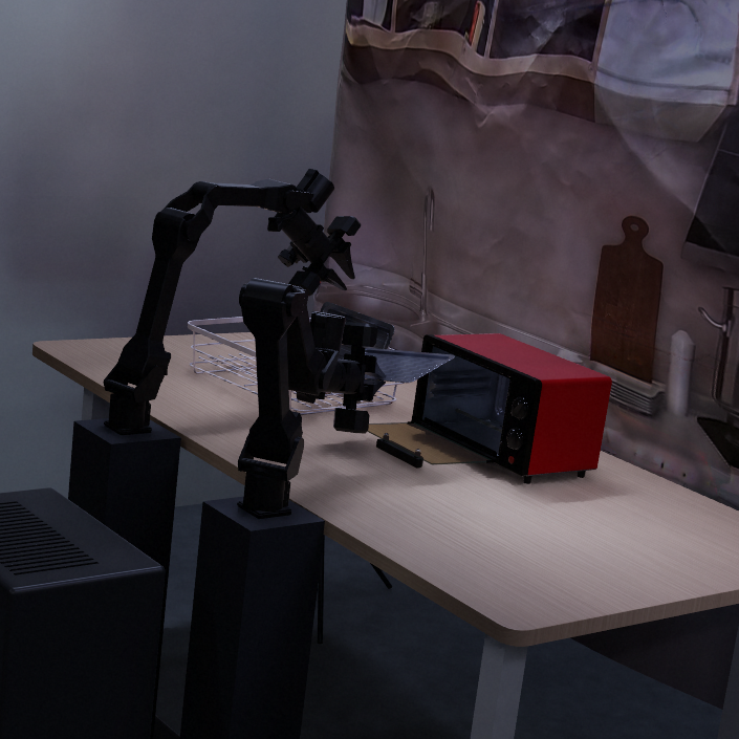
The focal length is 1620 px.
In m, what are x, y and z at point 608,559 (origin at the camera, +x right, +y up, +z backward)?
(0.372, -0.295, -2.518)

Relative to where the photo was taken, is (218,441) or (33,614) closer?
(33,614)

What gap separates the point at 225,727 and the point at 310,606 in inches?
9.12

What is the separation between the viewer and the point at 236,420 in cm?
301.5

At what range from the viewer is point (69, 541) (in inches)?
101.03

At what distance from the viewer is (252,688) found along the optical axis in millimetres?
2541

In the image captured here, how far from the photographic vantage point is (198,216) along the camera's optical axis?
9.302 ft

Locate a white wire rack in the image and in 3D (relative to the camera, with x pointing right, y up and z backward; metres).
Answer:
(197,329), at (-0.346, 0.080, -3.259)

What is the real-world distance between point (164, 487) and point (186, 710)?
428 millimetres

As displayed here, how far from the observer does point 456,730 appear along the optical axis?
11.591ft

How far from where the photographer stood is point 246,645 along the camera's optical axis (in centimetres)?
251.1

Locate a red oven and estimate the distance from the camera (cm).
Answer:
[491, 374], 311.7 cm

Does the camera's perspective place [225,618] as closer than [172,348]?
Yes

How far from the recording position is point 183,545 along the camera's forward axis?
4.421 metres

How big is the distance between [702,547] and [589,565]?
0.820ft

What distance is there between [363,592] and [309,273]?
1.389 meters

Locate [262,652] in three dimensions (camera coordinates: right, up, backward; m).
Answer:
(-0.168, -0.444, -2.535)

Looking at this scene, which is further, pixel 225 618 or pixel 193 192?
pixel 193 192

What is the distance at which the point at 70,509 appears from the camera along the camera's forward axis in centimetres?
270.7
